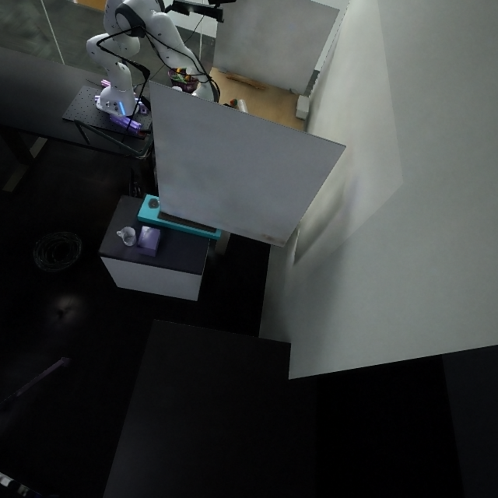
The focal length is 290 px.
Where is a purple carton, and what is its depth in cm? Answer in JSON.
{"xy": [152, 240], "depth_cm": 149.5}
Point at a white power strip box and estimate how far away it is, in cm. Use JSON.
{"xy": [303, 110], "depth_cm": 202.2}
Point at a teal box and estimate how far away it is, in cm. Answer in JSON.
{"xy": [152, 217], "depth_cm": 160.2}
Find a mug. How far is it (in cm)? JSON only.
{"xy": [126, 234], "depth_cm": 155.1}
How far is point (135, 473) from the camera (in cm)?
100.4
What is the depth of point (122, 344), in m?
1.835
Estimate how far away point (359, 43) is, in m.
1.355
